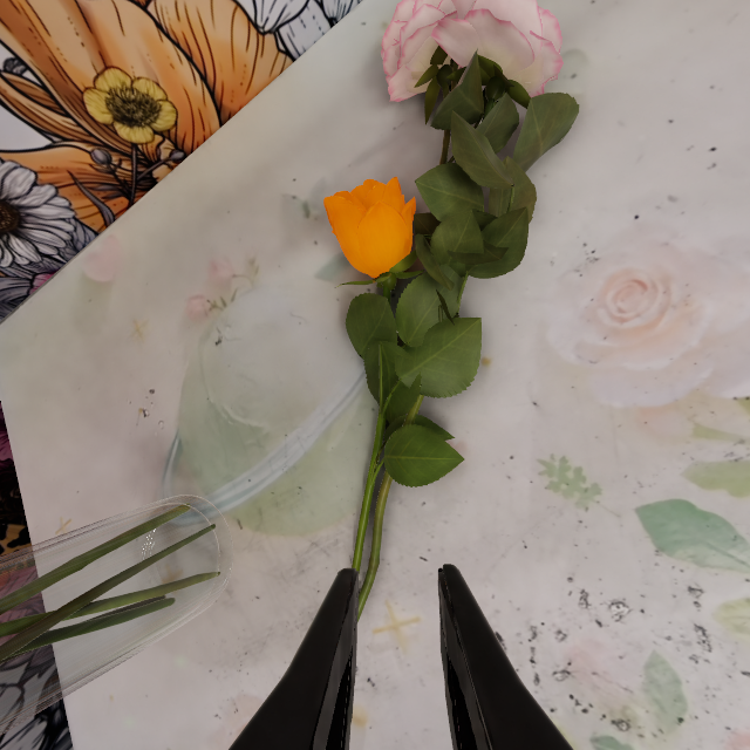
pixel (x=686, y=667) height off gripper centerline, wrist view = down: 11.3 cm
the clear glass vase near (x=66, y=643) horizontal offset from tool tip = left: 15.0 cm
the pale pink flower spray near (x=416, y=54) left/right from fingers = right: 1.1 cm
TCP correction for pixel (x=266, y=287) = left: 10.5 cm, then up: 5.3 cm
nearer to end effector the orange rose near (x=393, y=368) vs pixel (x=193, y=342) = the orange rose near (x=393, y=368)
range to the pale pink flower spray near (x=416, y=54) = 21.1 cm
